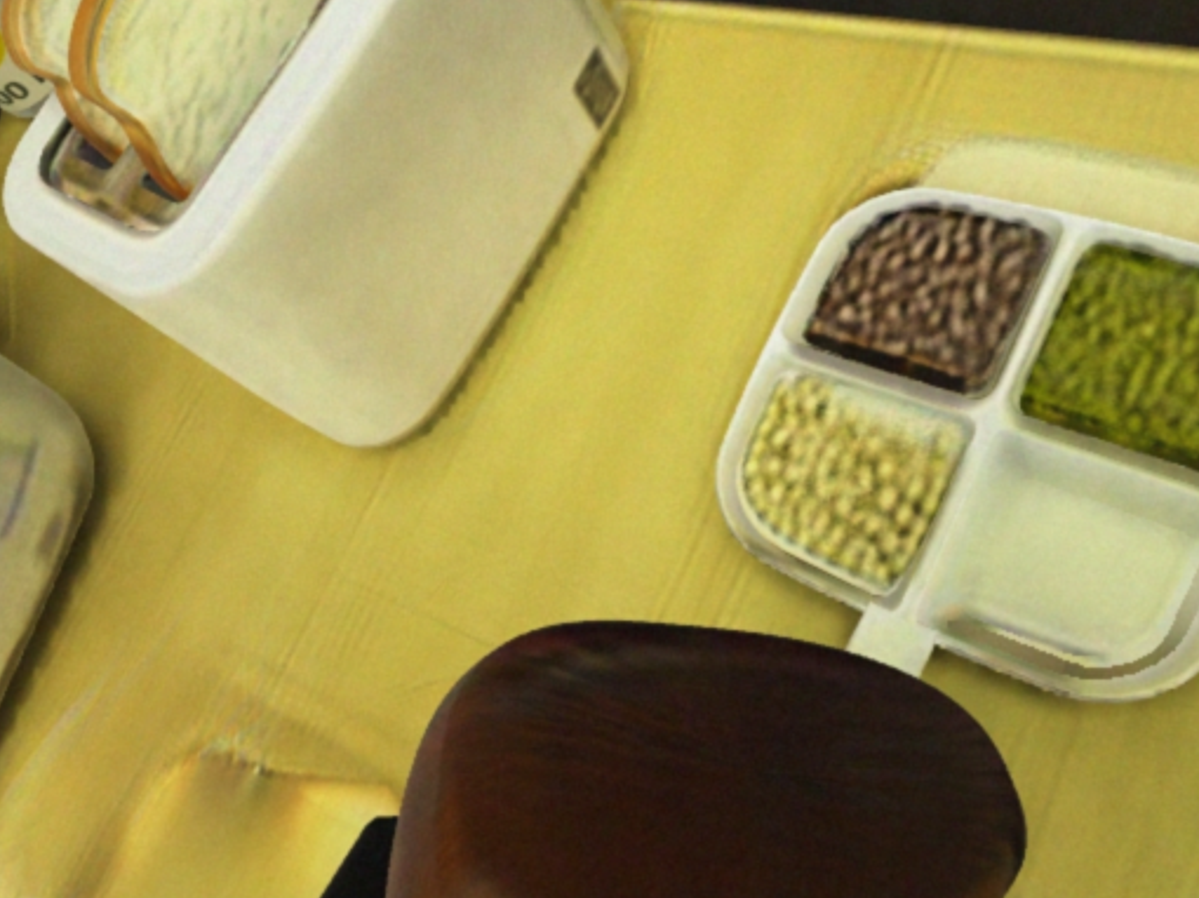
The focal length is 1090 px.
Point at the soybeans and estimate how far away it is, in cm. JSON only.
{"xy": [824, 454], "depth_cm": 37.4}
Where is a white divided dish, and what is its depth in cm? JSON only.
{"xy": [1002, 577], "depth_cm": 34.8}
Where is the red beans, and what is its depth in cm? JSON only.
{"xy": [955, 273], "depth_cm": 38.4}
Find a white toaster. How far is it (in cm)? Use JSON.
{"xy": [513, 74], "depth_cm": 41.3}
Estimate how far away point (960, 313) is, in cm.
37.8
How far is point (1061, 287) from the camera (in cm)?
36.5
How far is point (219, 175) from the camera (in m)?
0.35
